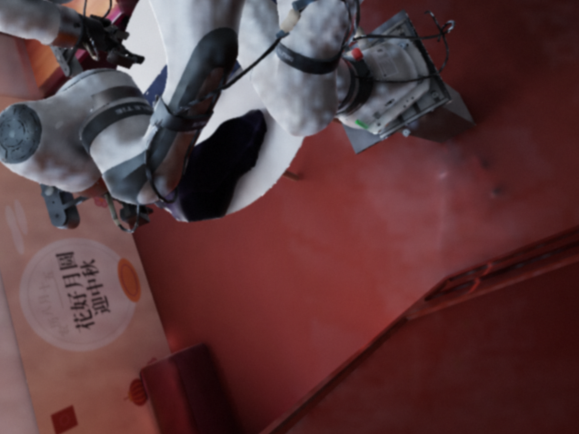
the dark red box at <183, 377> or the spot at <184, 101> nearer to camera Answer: The spot at <184, 101>
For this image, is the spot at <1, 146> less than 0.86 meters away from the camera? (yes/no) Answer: Yes
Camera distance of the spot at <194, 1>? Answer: 0.39 meters
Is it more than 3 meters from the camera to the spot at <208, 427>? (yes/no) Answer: No
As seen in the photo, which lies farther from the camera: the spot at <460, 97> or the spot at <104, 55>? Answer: The spot at <104, 55>
